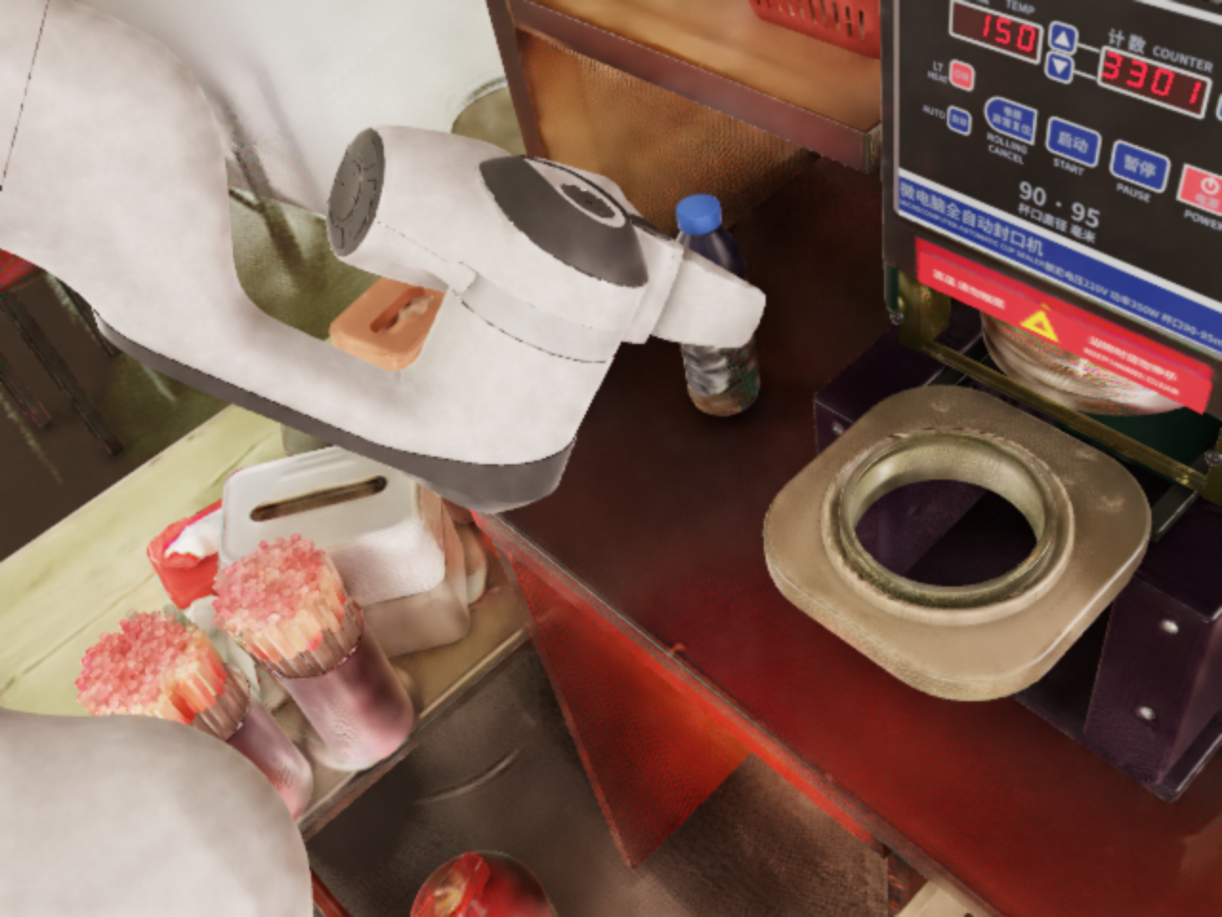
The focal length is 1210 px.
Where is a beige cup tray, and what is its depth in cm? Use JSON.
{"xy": [959, 660], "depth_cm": 53.6}
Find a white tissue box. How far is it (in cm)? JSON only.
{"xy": [358, 575], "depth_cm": 111.4}
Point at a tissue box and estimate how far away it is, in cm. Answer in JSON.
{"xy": [442, 621], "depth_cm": 118.3}
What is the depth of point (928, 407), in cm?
63.6
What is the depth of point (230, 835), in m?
0.333
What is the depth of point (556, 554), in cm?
85.6
